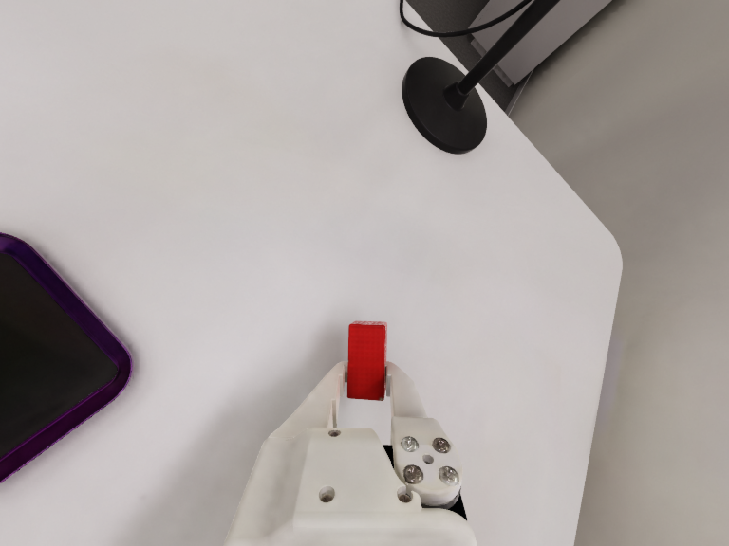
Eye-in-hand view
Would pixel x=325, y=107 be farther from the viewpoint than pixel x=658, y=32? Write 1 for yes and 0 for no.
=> 0
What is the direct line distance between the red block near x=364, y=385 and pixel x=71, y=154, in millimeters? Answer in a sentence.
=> The actual distance between the red block near x=364, y=385 and pixel x=71, y=154 is close to 216 mm.
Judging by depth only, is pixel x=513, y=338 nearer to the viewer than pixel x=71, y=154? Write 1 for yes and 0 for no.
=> 0
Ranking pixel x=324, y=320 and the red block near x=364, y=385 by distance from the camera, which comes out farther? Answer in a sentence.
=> Between pixel x=324, y=320 and the red block near x=364, y=385, the greater distance from the camera belongs to pixel x=324, y=320.
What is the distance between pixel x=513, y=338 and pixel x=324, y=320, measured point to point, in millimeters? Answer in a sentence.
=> The real-world distance between pixel x=513, y=338 and pixel x=324, y=320 is approximately 200 mm.
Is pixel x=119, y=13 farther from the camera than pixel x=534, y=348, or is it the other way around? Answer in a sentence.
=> Measured from the camera, the farther of pixel x=119, y=13 and pixel x=534, y=348 is pixel x=534, y=348.
